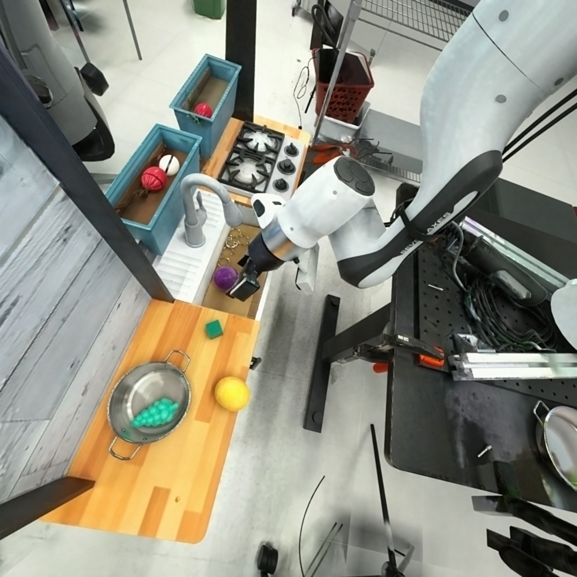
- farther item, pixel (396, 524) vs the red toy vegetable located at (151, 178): pixel (396, 524)
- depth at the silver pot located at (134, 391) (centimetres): 48
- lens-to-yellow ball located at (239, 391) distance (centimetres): 46
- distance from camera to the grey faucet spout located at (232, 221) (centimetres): 51
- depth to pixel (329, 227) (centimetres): 38
